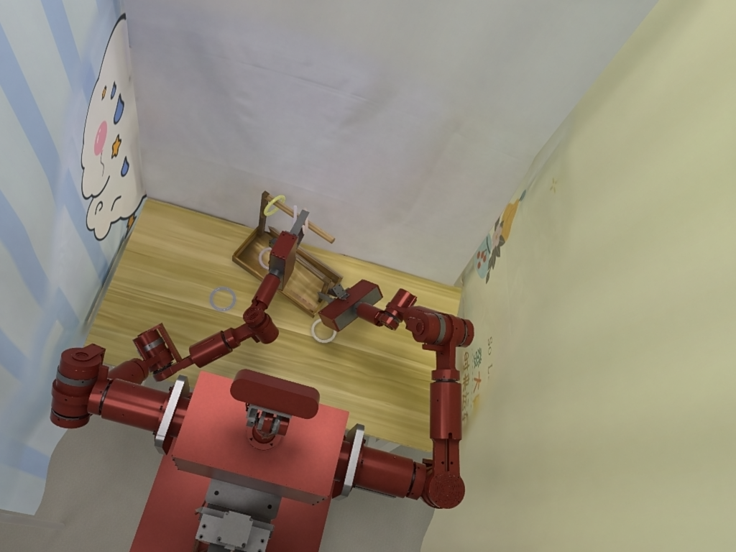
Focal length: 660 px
| measured depth of pixel (208, 480) | 2.14 m. |
| pixel (153, 540)/pixel (218, 514) farther from lens | Pixel (153, 540). |
| pixel (201, 399) vs pixel (317, 537) farther | Pixel (317, 537). |
| pixel (251, 268) depth value | 1.90 m. |
| pixel (199, 465) range from camera | 1.25 m. |
| point-to-point distance pixel (218, 514)–pixel (153, 540) | 0.84 m. |
| pixel (201, 399) ↔ pixel (199, 465) distance | 0.12 m. |
